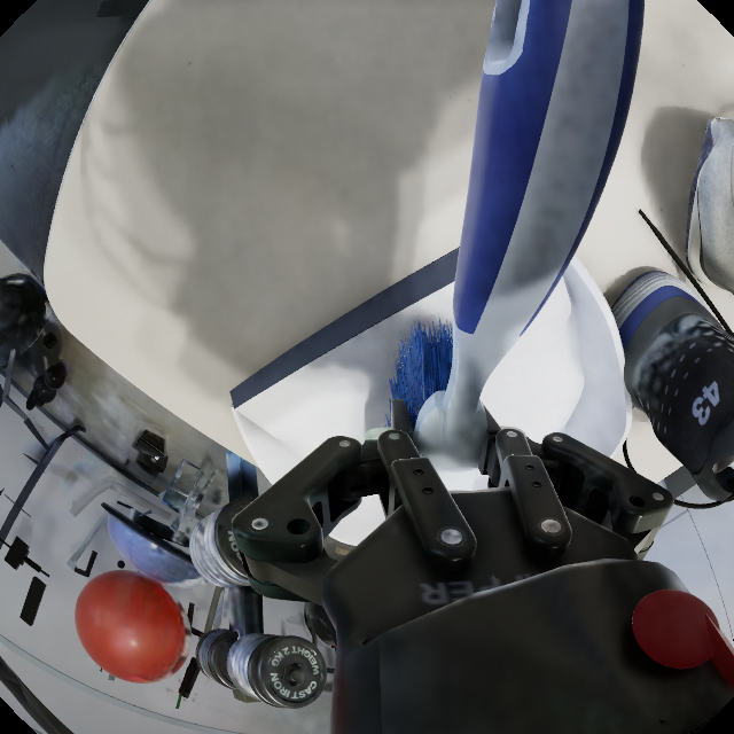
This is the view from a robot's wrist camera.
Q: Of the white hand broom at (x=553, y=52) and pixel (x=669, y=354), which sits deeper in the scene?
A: Pixel (x=669, y=354).
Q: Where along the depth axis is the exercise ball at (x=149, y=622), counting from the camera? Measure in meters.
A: 0.887 meters.
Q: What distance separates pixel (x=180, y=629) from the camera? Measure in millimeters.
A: 996 millimeters.
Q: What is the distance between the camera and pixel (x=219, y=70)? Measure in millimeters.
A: 109 millimeters.
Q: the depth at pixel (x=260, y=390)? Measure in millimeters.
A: 215 millimeters.
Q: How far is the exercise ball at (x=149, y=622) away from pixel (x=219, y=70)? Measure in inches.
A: 63.4 inches.
